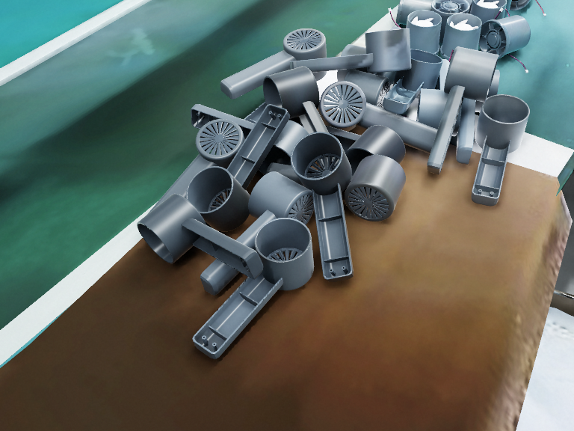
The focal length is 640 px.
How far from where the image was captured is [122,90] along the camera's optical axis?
1.004 metres

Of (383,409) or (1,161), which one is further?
(1,161)

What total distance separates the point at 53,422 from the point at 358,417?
0.946ft

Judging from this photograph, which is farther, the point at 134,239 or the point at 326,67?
the point at 326,67

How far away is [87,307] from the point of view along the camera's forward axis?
0.695m

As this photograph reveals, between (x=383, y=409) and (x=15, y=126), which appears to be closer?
(x=383, y=409)

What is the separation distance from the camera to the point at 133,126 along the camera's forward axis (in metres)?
0.939

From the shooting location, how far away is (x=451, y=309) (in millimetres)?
675

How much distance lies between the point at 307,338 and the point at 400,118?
0.334 meters

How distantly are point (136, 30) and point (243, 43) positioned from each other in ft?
0.662

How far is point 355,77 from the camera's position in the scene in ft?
2.896

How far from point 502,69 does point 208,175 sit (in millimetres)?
520

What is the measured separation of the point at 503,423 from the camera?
0.604 m

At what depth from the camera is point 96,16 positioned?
3.794 feet

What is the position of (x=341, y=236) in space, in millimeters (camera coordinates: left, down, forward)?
(-61, 24, 720)

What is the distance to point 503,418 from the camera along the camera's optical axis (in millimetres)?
606

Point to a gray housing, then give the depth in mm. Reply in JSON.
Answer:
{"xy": [247, 303], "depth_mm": 681}

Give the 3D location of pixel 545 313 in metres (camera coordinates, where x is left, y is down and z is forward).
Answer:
(-0.282, 0.107, 0.693)
